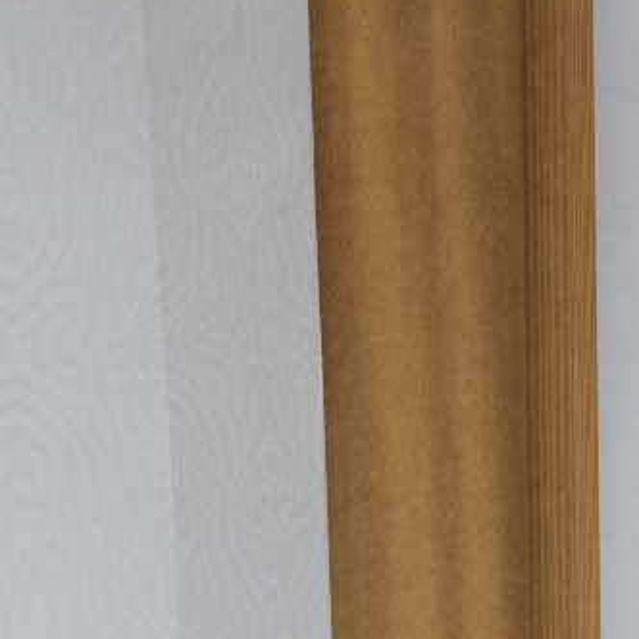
(1) Does the camera see the spot at pixel (12,376) from a shorter distance than the spot at pixel (589,332)? (Y/N)
Solution: Y
(2) does the spot at pixel (191,270) sit further than 23 inches away from the lens
(Y/N)
Solution: N
(3) Checking: how far is the spot at pixel (99,397) from my camera right now? Tell me briefly.
Solution: Looks like 11.2 inches.
(4) what depth is the spot at pixel (58,178) at
Tell me briefly.
Solution: Approximately 11.1 inches.
